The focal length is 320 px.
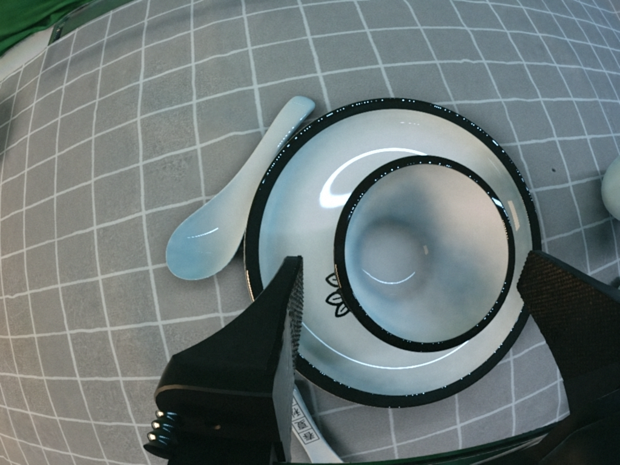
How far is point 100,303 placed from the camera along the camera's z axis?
0.195 m

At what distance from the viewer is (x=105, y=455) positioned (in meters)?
0.179

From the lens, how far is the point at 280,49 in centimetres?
21.5

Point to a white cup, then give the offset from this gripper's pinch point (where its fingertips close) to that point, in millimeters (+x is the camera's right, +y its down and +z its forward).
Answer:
(412, 260), offset (13, -1, 58)

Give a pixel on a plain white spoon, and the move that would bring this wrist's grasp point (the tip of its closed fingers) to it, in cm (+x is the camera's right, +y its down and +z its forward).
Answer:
(217, 230), offset (-10.5, -1.8, 7.5)

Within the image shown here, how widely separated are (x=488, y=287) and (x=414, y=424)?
4.85 inches

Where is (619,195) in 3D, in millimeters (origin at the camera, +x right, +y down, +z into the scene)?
(243, -29, 161)

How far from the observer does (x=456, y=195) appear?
132mm

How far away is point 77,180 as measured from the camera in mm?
207

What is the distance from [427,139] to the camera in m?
0.193

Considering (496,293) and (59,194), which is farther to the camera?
(59,194)

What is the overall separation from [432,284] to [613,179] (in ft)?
0.621

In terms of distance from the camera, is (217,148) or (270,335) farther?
(217,148)

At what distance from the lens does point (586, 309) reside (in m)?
0.079

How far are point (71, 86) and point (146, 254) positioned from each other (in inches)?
7.63

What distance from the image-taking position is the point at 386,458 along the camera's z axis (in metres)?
0.176

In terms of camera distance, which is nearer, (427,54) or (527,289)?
(527,289)

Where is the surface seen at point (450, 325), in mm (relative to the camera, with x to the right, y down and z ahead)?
(60, 39, 121)

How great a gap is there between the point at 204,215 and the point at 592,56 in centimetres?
42.8
